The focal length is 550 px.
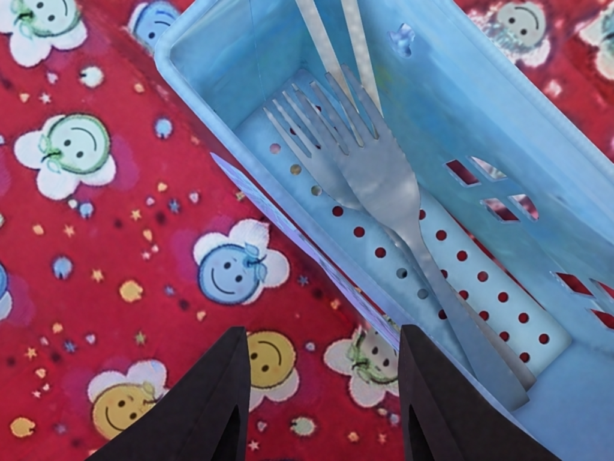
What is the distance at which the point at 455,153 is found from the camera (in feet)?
0.652

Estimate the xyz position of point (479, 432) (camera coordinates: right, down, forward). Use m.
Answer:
(0.021, 0.025, 0.067)

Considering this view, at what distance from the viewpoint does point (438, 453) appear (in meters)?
0.075

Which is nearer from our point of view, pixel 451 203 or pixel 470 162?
pixel 470 162

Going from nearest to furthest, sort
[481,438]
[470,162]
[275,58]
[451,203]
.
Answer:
[481,438] < [470,162] < [275,58] < [451,203]

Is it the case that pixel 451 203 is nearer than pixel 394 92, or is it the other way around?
pixel 394 92

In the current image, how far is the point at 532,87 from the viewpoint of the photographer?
135mm

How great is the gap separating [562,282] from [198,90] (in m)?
0.159

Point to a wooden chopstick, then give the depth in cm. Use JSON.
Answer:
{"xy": [354, 24], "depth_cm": 16.1}

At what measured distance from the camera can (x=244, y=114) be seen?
25.2cm

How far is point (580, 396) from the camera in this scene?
0.230m

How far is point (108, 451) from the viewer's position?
0.065 meters

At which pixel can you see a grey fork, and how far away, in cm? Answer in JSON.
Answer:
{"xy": [394, 185], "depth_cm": 20.3}

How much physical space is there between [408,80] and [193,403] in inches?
5.35

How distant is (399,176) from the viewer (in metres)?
0.201

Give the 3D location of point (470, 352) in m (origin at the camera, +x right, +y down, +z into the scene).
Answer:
(0.069, 0.052, 0.234)

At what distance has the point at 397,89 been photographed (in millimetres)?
192

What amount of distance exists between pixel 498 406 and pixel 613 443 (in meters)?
0.095
